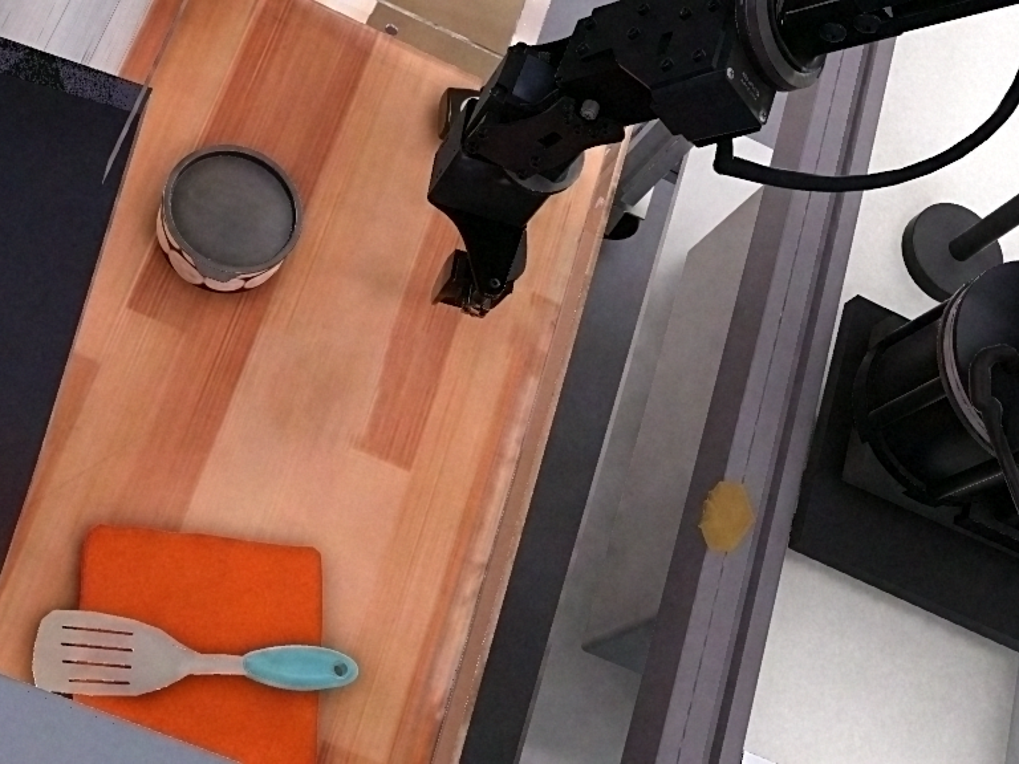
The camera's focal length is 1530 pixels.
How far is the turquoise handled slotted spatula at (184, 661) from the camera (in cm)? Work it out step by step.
Actual span ≈ 13.8 cm
Edge pixels: (34, 648), (356, 677)
Span in pixels = √((356 − 34)² + (677 − 648)²) = 323 px
Depth = focal length × actual span ÷ span in pixels = 1530 × 13.8 ÷ 323 = 65.4 cm
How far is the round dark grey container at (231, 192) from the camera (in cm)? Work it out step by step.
Actual span ≈ 7.1 cm
Edge pixels: (194, 285), (260, 152)
Span in pixels = √((260 − 194)² + (285 − 152)²) = 148 px
Depth = focal length × actual span ÷ span in pixels = 1530 × 7.1 ÷ 148 = 73.4 cm
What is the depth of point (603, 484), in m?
1.149
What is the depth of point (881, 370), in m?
0.717
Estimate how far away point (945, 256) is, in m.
0.857
